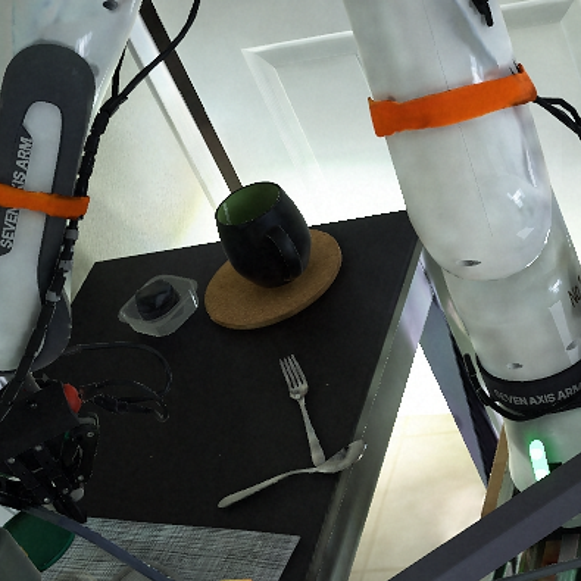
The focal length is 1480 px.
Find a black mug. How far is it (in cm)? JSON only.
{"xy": [275, 243], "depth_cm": 173.7}
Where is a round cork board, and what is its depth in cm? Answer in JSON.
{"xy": [227, 302], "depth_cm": 183.6}
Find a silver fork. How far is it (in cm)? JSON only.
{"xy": [315, 453], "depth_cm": 156.2}
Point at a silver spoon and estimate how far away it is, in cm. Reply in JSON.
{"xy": [339, 459], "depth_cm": 154.2}
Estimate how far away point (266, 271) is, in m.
1.78
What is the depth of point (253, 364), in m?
1.73
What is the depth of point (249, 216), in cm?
184.8
